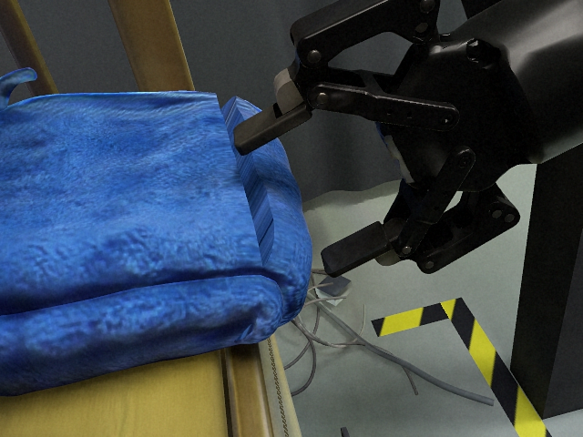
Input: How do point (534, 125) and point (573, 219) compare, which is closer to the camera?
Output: point (534, 125)
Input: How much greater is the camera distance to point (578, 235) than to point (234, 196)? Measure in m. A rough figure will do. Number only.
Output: 0.46
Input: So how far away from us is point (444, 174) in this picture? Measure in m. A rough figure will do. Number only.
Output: 0.25
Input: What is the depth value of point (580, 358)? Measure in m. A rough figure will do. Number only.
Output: 0.85
